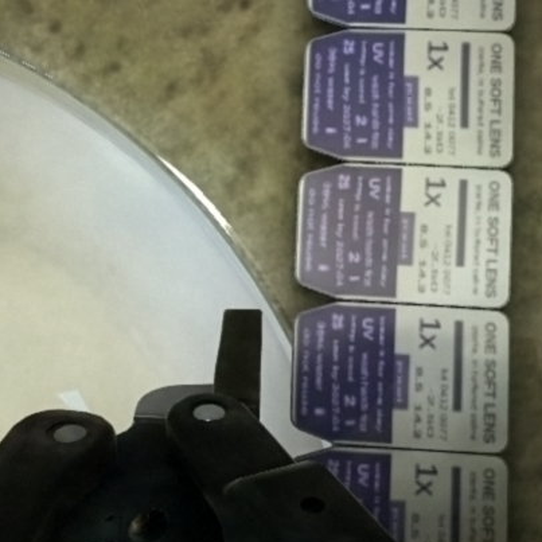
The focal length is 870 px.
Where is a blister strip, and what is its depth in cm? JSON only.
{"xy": [371, 240], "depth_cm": 18.2}
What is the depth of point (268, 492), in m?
0.096
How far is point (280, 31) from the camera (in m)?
0.195
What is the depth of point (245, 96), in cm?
19.4
